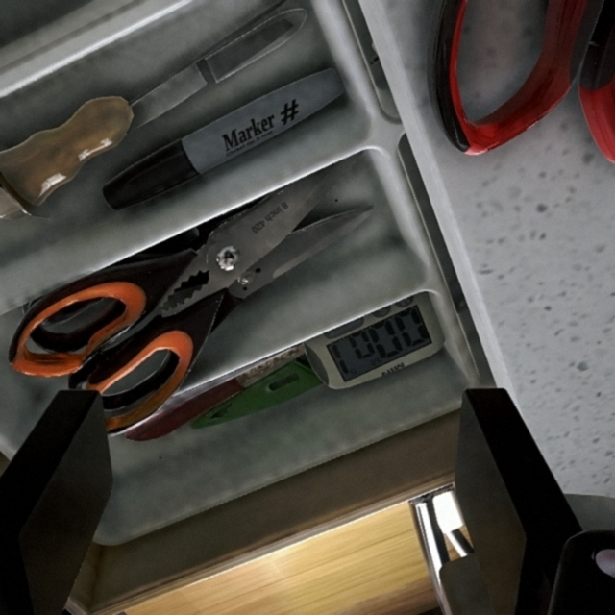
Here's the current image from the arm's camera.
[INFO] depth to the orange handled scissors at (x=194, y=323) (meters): 0.369
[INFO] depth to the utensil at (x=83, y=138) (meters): 0.326
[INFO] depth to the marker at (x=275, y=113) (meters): 0.339
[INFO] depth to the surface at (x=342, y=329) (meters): 0.413
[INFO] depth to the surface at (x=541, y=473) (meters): 0.092
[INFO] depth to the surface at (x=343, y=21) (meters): 0.295
